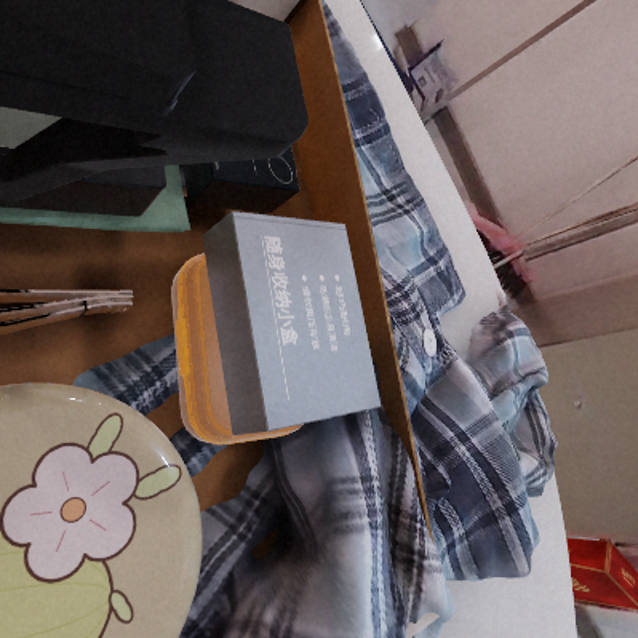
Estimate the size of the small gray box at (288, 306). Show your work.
Physical span ~ 6.5 cm
Endpoints: (275, 216), (307, 423)
Apparent span = sqrt((307 - 275)**2 + (423 - 216)**2) = 209 px
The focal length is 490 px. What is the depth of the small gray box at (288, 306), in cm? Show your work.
Depth = focal length * physical span / apparent span = 490 * 6.5 / 209 = 15.2 cm
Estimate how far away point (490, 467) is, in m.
0.20
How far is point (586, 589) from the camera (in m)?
1.33
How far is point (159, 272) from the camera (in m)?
0.17
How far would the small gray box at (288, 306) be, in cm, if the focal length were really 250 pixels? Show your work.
Depth = focal length * physical span / apparent span = 250 * 6.5 / 209 = 7.8 cm
